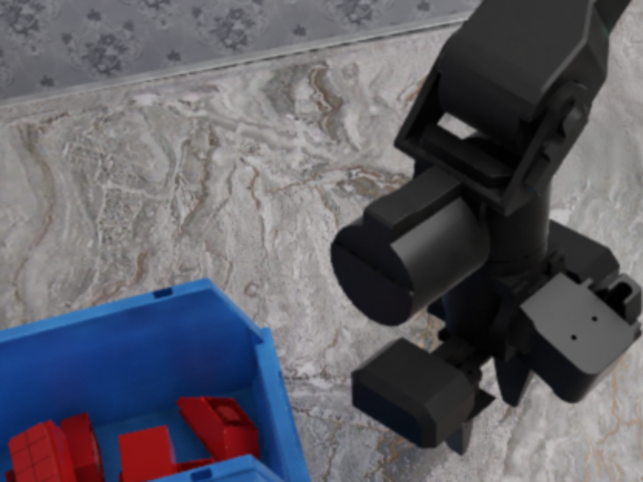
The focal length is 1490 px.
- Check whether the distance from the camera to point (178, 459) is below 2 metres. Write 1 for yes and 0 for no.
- 1
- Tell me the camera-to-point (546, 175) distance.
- 0.736 metres.
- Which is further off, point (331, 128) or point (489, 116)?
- The farther one is point (331, 128).
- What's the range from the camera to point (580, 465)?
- That's 0.989 metres.
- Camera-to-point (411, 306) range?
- Its depth is about 0.735 metres.
